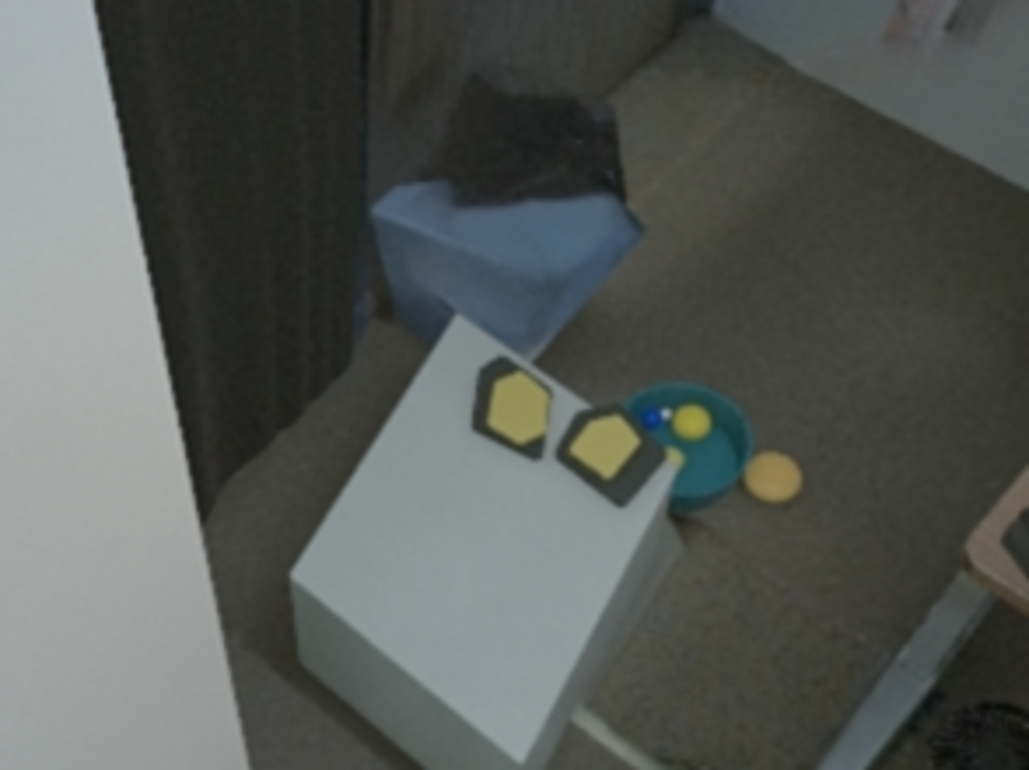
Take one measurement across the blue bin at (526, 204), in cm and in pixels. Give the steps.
True size ≈ 53.3 cm
Edge pixels: (422, 339), (600, 94)
Size in the image = √((600 − 422)² + (339 − 94)²) = 303 px
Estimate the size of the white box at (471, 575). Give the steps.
True size ≈ 61.7 cm
Edge pixels: (383, 734), (573, 392)
Size in the image = √((573 − 383)² + (734 − 392)²) = 391 px
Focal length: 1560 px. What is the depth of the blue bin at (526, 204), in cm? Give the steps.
Depth = focal length × true size ÷ size in the image = 1560 × 53.3 ÷ 303 = 274.4 cm
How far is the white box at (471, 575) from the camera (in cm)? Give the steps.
Depth = focal length × true size ÷ size in the image = 1560 × 61.7 ÷ 391 = 246.2 cm
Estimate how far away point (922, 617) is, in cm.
258.9
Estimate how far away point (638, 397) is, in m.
2.733
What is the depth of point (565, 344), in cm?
288.1
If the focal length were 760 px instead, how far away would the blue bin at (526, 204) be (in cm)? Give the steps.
Depth = focal length × true size ÷ size in the image = 760 × 53.3 ÷ 303 = 133.7 cm
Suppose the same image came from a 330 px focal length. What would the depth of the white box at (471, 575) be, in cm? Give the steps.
Depth = focal length × true size ÷ size in the image = 330 × 61.7 ÷ 391 = 52.1 cm
